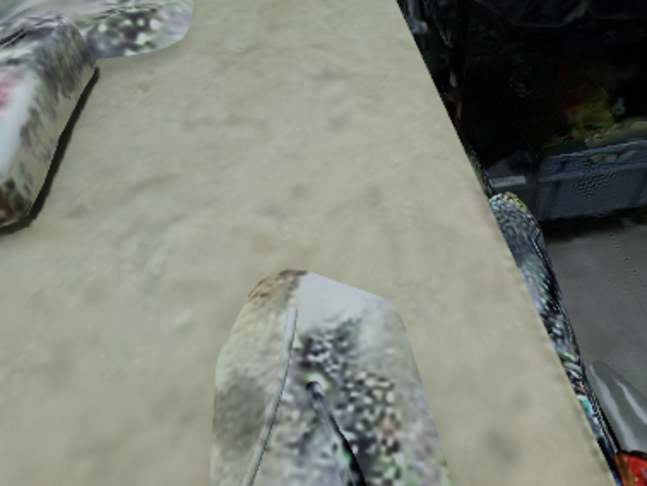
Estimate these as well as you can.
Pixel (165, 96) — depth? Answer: Roughly 24.1 centimetres.
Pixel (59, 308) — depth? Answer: Roughly 16.8 centimetres.
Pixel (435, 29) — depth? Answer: Roughly 134.2 centimetres.
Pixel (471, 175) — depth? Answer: Roughly 18.2 centimetres.
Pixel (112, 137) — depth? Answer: Roughly 22.4 centimetres.
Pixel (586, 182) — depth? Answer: Roughly 111.2 centimetres.
